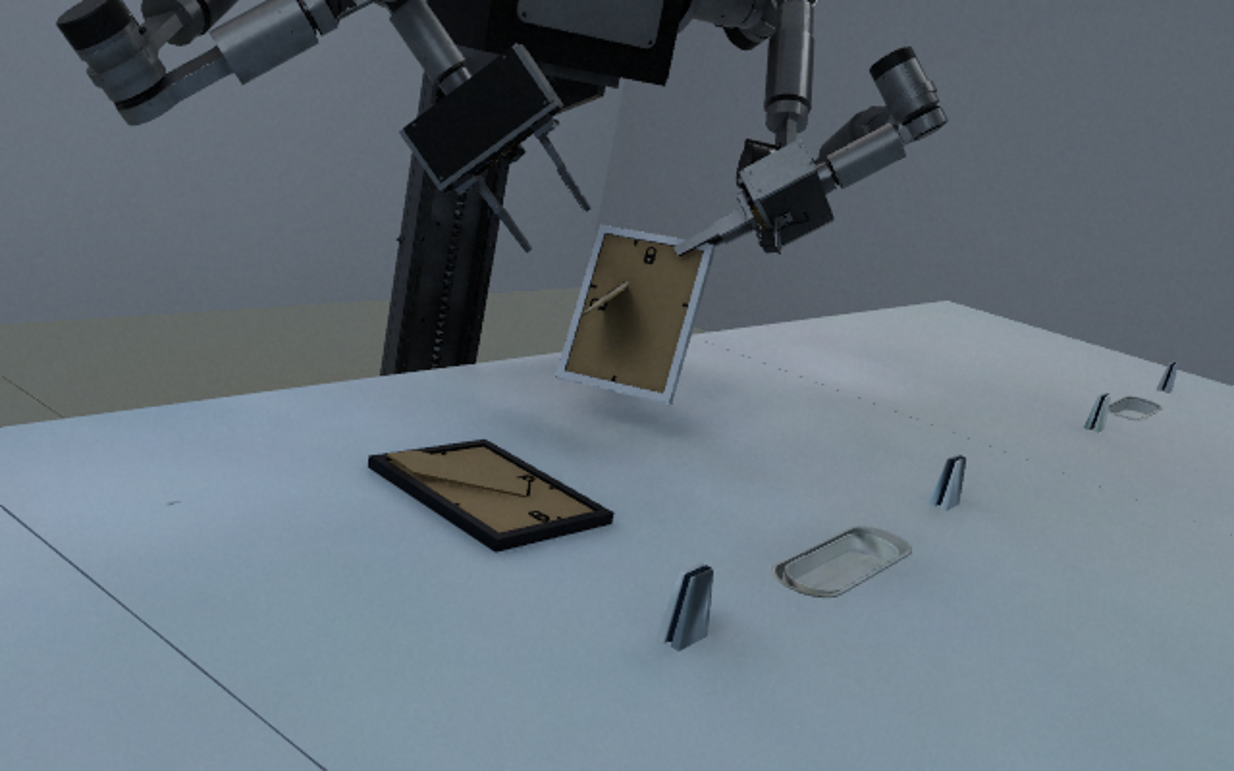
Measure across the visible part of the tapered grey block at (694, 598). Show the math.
Real size ≈ 6.9 cm
Edges: (675, 649), (707, 566)
Apparent size = √((707 - 675)² + (649 - 566)²) = 89 px
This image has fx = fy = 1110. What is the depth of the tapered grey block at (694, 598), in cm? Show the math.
Depth = focal length × real size / apparent size = 1110 × 6.9 / 89 = 86.1 cm
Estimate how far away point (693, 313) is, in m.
1.312
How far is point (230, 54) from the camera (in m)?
1.101
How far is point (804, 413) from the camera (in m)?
1.599
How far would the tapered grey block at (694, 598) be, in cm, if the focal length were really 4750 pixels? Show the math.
Depth = focal length × real size / apparent size = 4750 × 6.9 / 89 = 368.3 cm
